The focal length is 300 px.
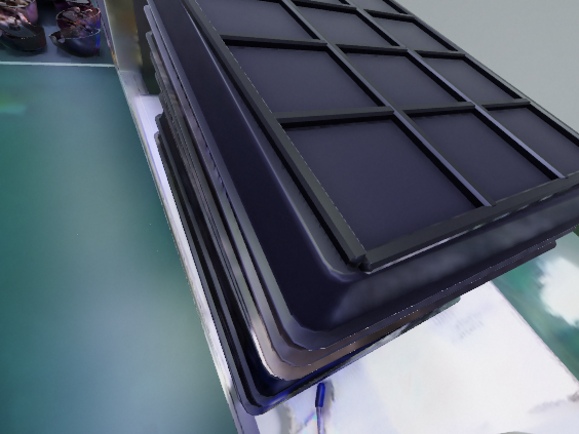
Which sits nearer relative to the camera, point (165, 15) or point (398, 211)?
point (398, 211)

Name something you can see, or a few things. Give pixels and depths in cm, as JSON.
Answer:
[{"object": "black tray", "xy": [368, 228], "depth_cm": 11.8}, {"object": "blue air gun", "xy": [320, 387], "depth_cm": 35.2}, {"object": "dark housing", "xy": [72, 39], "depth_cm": 65.8}]

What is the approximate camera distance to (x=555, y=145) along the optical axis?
0.212 meters

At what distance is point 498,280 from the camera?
21.45 inches

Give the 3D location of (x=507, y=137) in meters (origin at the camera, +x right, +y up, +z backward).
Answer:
(0.152, 0.055, -0.194)

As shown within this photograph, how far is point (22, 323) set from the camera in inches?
14.40

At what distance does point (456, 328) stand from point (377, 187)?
0.431 metres

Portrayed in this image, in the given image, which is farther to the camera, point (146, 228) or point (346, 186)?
point (146, 228)

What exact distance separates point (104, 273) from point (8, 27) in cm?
59.9

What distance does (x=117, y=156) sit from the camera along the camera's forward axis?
54.7 centimetres

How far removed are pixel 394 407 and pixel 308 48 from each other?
40.7 centimetres

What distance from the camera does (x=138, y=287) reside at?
0.413 meters

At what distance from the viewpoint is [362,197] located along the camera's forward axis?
12.9 centimetres

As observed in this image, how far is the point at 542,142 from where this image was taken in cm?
21.0

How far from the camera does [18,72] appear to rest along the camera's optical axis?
0.630 m

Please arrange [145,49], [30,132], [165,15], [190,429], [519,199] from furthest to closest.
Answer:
[145,49]
[30,132]
[190,429]
[165,15]
[519,199]

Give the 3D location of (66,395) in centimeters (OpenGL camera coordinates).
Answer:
(-22.5, -18.3, -33.2)

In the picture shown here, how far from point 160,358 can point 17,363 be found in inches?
5.29
